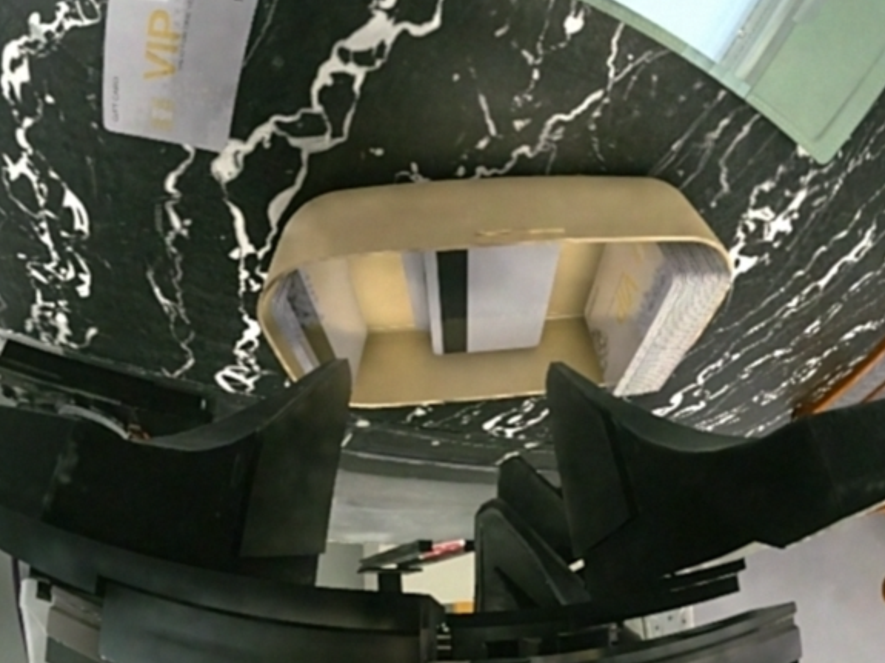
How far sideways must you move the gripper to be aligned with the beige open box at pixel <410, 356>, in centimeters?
Left 1.8 centimeters.
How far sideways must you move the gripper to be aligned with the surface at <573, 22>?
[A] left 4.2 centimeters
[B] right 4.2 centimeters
[B]
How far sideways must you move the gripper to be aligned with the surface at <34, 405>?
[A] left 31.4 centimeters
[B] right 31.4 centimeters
[A]
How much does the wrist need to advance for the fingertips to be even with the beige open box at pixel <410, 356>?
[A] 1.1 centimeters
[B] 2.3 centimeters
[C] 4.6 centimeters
[C]
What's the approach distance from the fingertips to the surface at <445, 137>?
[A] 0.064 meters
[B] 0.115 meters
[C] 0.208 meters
[A]
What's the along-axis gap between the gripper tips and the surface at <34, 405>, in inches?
0.5 inches.
